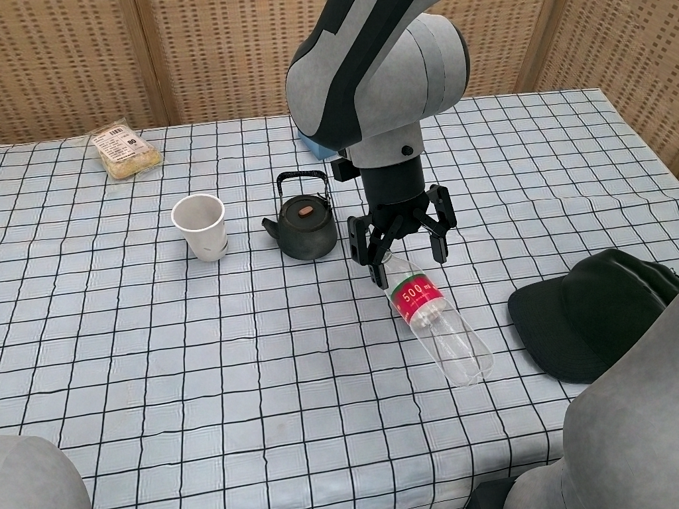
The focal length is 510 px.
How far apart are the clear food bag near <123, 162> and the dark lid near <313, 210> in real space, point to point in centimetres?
35.5

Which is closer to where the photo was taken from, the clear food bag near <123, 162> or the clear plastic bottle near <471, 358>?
clear plastic bottle

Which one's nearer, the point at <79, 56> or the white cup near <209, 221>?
white cup near <209, 221>

